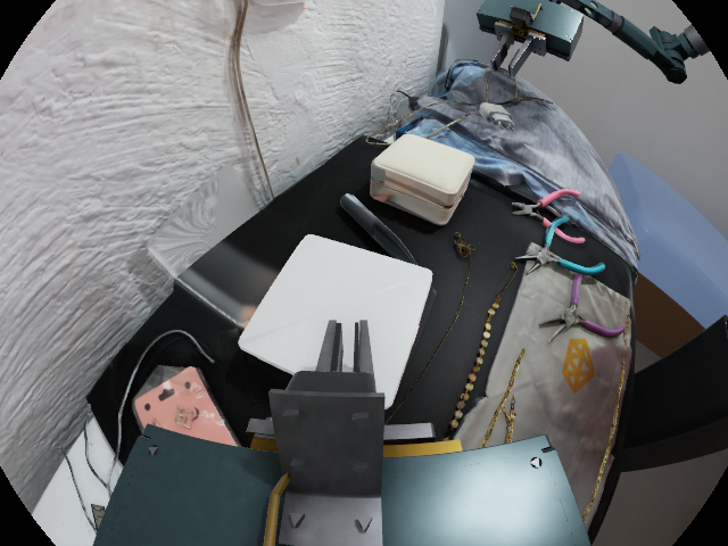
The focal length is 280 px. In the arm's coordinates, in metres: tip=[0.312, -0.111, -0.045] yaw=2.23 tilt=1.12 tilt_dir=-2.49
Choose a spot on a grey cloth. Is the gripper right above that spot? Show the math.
Grey cloth: at (549, 378)
Going straight down, the gripper lands at: (350, 351)
Gap right in the picture ≈ 0.168 m
Gap up in the picture ≈ -0.024 m
Picture right, in the arm's axes = (cos(yaw), sin(yaw)) = (cos(2.23), sin(2.23)) = (-0.612, 0.790)
Picture up, in the arm's axes = (-sin(yaw), cos(yaw)) = (-0.790, -0.612)
Move = gap right · picture right + gap up · picture up = 0.168 · (-0.612, 0.790) + (-0.024) · (-0.790, -0.612) = (-0.084, 0.147) m
Goal = tip + move = (0.312, -0.111) + (-0.084, 0.147) = (0.228, 0.036) m
Length of the move = √((-0.084)² + 0.147²) = 0.169 m
Lined up (within 0.02 m)? 0.169 ≥ 0.02, so no
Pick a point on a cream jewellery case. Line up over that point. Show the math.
Cream jewellery case: at (437, 184)
Going straight down, the gripper lands at: (350, 351)
Gap right in the picture ≈ 0.081 m
Gap up in the picture ≈ 0.162 m
Picture right, in the arm's axes = (cos(yaw), sin(yaw)) = (cos(2.23), sin(2.23)) = (-0.612, 0.790)
Picture up, in the arm's axes = (-sin(yaw), cos(yaw)) = (-0.790, -0.612)
Move = gap right · picture right + gap up · picture up = 0.081 · (-0.612, 0.790) + 0.162 · (-0.790, -0.612) = (-0.178, -0.035) m
Goal = tip + move = (0.312, -0.111) + (-0.178, -0.035) = (0.134, -0.146) m
Length of the move = √((-0.178)² + (-0.035)²) = 0.181 m
Lined up already (within 0.02 m)? 0.181 ≥ 0.02, so no
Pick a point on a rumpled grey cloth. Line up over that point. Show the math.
Rumpled grey cloth: at (547, 129)
Going straight down, the gripper lands at: (350, 351)
Gap right in the picture ≈ 0.296 m
Gap up in the picture ≈ 0.315 m
Picture right, in the arm's axes = (cos(yaw), sin(yaw)) = (cos(2.23), sin(2.23)) = (-0.612, 0.790)
Picture up, in the arm's axes = (-sin(yaw), cos(yaw)) = (-0.790, -0.612)
Move = gap right · picture right + gap up · picture up = 0.296 · (-0.612, 0.790) + 0.315 · (-0.790, -0.612) = (-0.430, 0.041) m
Goal = tip + move = (0.312, -0.111) + (-0.430, 0.041) = (-0.118, -0.070) m
Length of the move = √((-0.430)² + 0.041²) = 0.432 m
Lined up already (within 0.02 m)? 0.432 ≥ 0.02, so no
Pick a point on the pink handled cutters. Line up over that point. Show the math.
Pink handled cutters: at (540, 204)
Going straight down, the gripper lands at: (350, 351)
Gap right in the picture ≈ 0.232 m
Gap up in the picture ≈ 0.182 m
Picture right, in the arm's axes = (cos(yaw), sin(yaw)) = (cos(2.23), sin(2.23)) = (-0.612, 0.790)
Picture up, in the arm's axes = (-sin(yaw), cos(yaw)) = (-0.790, -0.612)
Move = gap right · picture right + gap up · picture up = 0.232 · (-0.612, 0.790) + 0.182 · (-0.790, -0.612) = (-0.286, 0.072) m
Goal = tip + move = (0.312, -0.111) + (-0.286, 0.072) = (0.026, -0.039) m
Length of the move = √((-0.286)² + 0.072²) = 0.295 m
Lined up already (within 0.02 m)? 0.295 ≥ 0.02, so no
